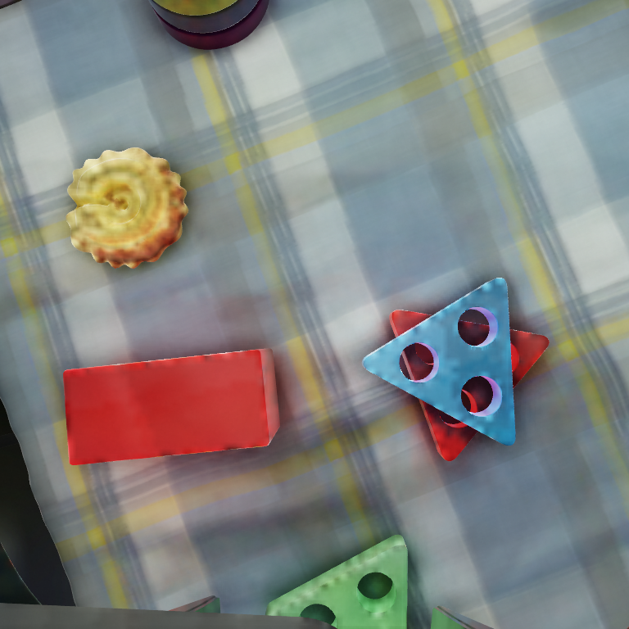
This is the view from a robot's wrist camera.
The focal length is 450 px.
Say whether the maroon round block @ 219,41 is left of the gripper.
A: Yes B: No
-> A
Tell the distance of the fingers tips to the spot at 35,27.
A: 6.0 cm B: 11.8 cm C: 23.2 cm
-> C
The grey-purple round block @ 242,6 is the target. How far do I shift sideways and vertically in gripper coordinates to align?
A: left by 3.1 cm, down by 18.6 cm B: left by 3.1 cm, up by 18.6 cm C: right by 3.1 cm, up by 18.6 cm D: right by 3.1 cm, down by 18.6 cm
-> B
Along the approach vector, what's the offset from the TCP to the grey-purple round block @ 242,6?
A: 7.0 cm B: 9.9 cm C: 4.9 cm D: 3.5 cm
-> A
